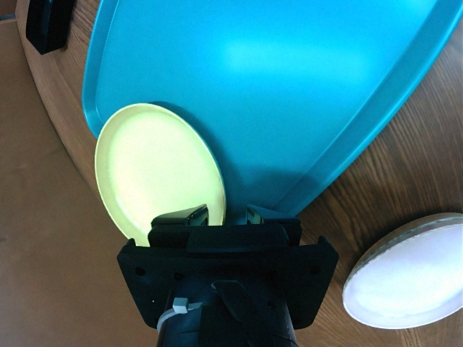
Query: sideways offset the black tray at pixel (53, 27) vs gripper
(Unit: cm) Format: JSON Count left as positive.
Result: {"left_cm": 27.0}
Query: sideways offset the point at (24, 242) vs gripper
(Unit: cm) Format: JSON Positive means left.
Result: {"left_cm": 37.0}
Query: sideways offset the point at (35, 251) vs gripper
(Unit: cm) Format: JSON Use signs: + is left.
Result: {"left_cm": 35.1}
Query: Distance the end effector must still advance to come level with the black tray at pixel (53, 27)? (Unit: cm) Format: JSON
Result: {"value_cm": 8.0}
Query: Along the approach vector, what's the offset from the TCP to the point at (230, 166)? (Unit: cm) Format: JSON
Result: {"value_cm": 2.2}
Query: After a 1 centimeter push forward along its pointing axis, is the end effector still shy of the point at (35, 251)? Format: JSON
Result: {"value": true}
